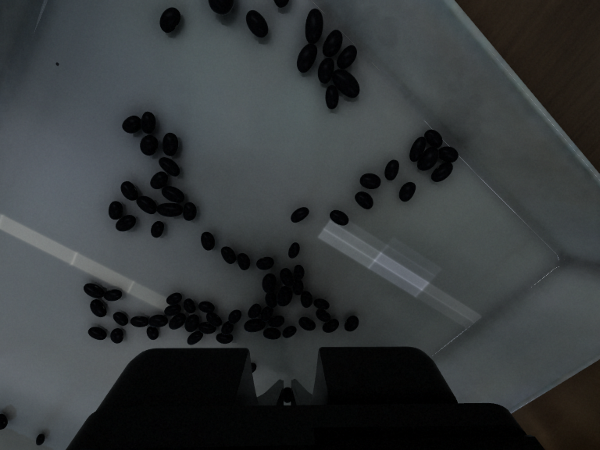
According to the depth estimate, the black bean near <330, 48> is 9.6 centimeters from the camera.
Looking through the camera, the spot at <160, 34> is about 10.0 centimeters away.
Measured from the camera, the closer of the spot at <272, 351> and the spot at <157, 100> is the spot at <157, 100>.
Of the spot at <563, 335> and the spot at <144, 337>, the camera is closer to the spot at <563, 335>.
